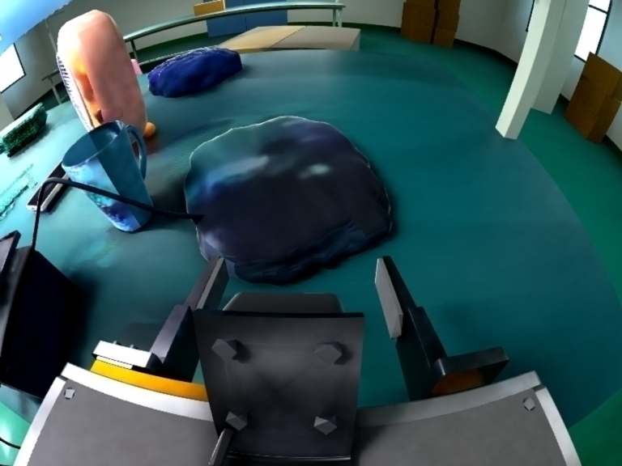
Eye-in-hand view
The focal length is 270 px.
For the TCP to aim directly at the blue cup located at (105, 171), the required in-plane correction is 0.200 m to the left and 0.037 m up.
The fingertips will meet the orange fan located at (104, 91) after a gripper-frame move of 0.291 m to the left, 0.131 m up and 0.222 m forward.
The left/right displacement of the point at (432, 178) relative to the tool tip is 0.176 m to the right.
